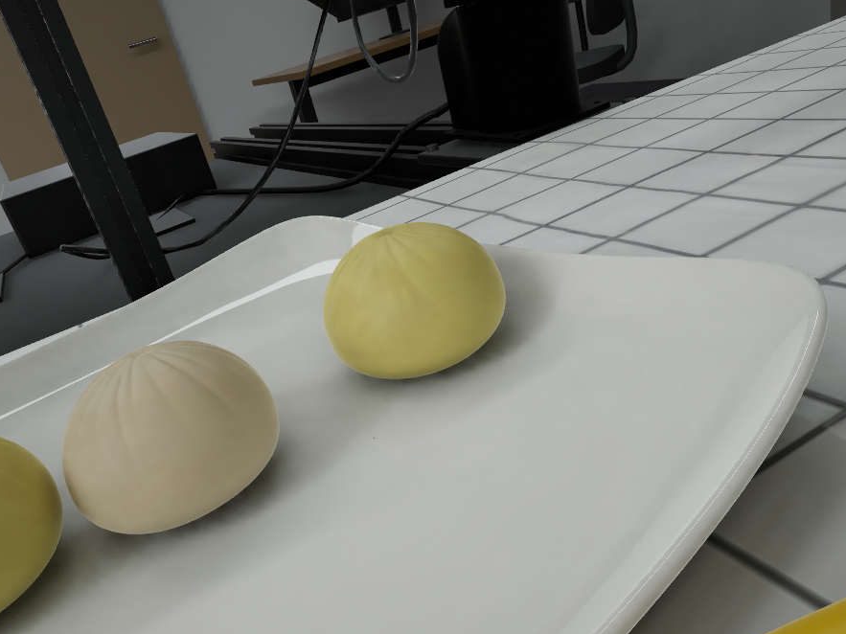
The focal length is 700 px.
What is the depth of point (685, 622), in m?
0.110
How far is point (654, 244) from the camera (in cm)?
24.4
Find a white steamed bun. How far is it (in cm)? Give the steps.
Location: (209, 419)
Endpoints: (66, 484), (266, 384)
Apparent span = √((266 − 66)² + (484 − 384)²) = 224 px
Real span ≈ 4.8 cm
Depth = focal length × real span ÷ apparent span = 700 × 4.8 ÷ 224 = 15.0 cm
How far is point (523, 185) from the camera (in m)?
0.357
